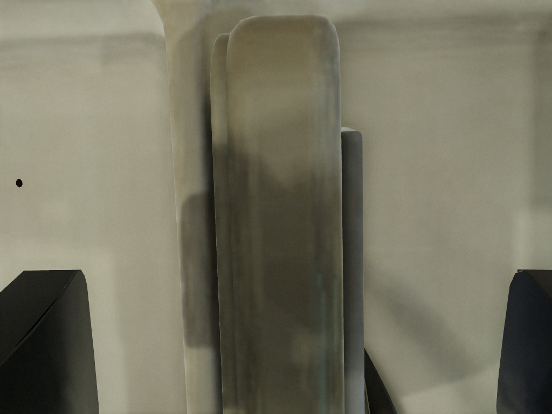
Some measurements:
How much left-right adjustment before the fingers are lined up with the surface at (433, 397)? Roughly is fine. Write numbers in words.
Answer:
three centimetres right
How much left-right adjustment before the fingers are lined up with the surface at (129, 345)? Roughly is fine. Write numbers in words.
Answer:
four centimetres left
Tell me whether the jaws would still fall short of the surface at (433, 397) once pushed 2 centimetres along their axis. Yes or no?
Answer:
yes
